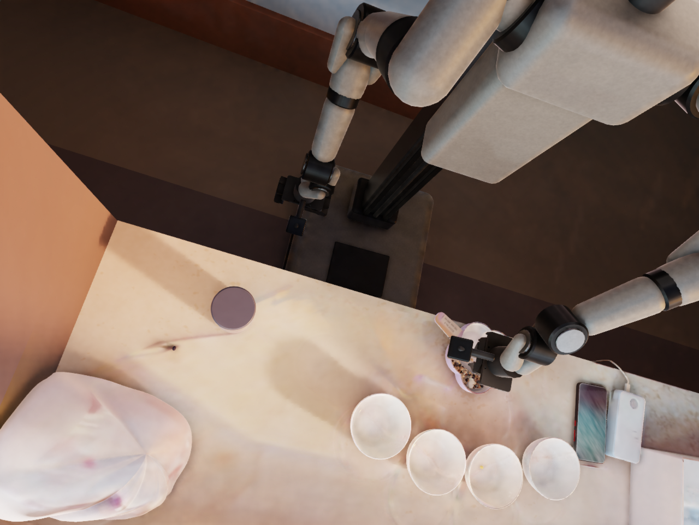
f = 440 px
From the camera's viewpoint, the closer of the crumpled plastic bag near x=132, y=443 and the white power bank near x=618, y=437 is the crumpled plastic bag.
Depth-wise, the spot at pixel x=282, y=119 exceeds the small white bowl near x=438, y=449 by 869 millimetres.
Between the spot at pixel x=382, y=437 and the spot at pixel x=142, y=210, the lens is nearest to the spot at pixel x=382, y=437.
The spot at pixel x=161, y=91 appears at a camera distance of 1681 millimetres.
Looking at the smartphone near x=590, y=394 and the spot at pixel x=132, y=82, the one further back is the spot at pixel x=132, y=82.
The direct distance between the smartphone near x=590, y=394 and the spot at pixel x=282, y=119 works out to 1415 millimetres.
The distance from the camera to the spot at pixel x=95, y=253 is 792 millimetres.
